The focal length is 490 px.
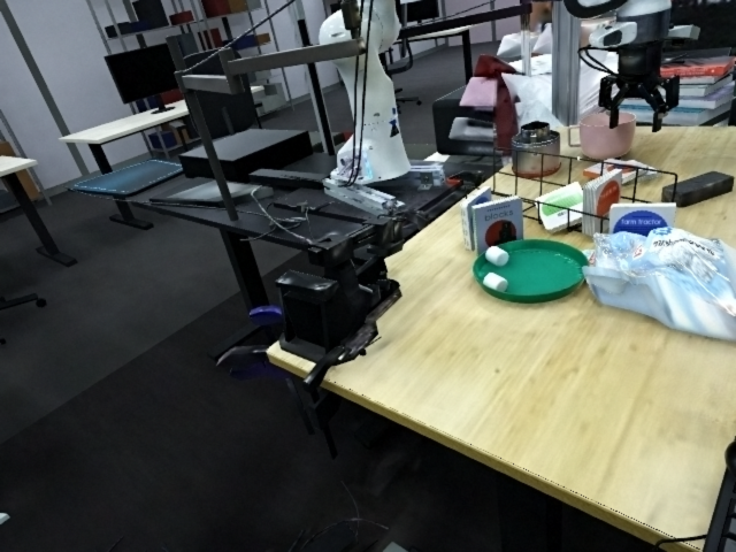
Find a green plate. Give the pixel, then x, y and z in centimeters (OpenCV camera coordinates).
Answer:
(543, 281), at (28.7, 0.8, 79.8)

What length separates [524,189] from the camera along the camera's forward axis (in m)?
1.150

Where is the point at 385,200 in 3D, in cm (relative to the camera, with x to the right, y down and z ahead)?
(4.2, -17.8, 115.2)

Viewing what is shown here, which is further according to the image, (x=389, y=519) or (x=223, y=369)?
(x=223, y=369)

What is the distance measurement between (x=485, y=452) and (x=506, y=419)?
0.179 ft

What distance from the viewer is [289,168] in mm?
1742

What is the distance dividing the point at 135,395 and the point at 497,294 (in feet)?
5.724

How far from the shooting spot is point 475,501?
1.307 m

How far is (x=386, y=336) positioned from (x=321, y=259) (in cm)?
15.8

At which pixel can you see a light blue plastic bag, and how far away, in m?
[681,269], 0.641 m

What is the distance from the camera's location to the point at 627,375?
59.7cm

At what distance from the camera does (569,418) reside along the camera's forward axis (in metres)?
0.559

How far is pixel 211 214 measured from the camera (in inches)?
57.13

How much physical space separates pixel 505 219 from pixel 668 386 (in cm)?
40.2

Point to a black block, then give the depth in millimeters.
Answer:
[714,184], 929 millimeters

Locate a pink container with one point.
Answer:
(595, 147)

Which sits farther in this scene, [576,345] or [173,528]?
[173,528]

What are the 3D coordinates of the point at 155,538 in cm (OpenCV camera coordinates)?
(-60.8, 75.3, 139.6)

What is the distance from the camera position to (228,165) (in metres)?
1.630

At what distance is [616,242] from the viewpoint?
0.754 metres

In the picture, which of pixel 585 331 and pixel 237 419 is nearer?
pixel 585 331
